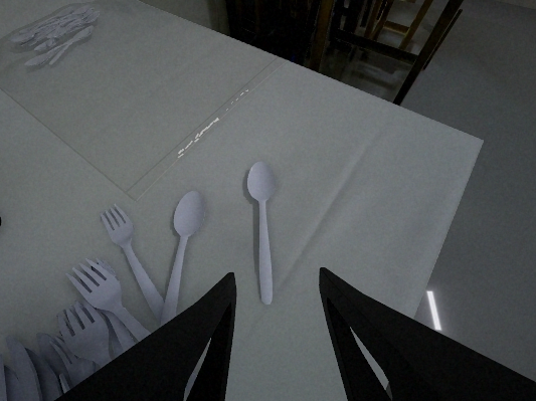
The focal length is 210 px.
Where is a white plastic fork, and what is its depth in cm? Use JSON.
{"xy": [82, 346], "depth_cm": 15.8}
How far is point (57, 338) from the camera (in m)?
0.167
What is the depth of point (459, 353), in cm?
4.4
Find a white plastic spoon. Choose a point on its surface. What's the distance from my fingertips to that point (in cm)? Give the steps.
Where the fingertips would meet: at (277, 280), depth ≈ 11.1 cm
White plastic spoon: at (261, 184), depth ≈ 24.0 cm
Ahead = object depth − fingertip depth = 24.0 − 11.1 = 12.9 cm
Right of the fingertips ≈ -1.2 cm
Down from the fingertips ≈ -6.1 cm
Distance = √(ahead² + right² + down²) = √(12.9² + (-1.2)² + (-6.1)²) = 14.3 cm
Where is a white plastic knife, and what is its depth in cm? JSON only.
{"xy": [21, 363], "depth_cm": 16.9}
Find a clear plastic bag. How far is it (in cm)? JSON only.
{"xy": [151, 61], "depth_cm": 34.4}
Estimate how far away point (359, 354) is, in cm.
8.2
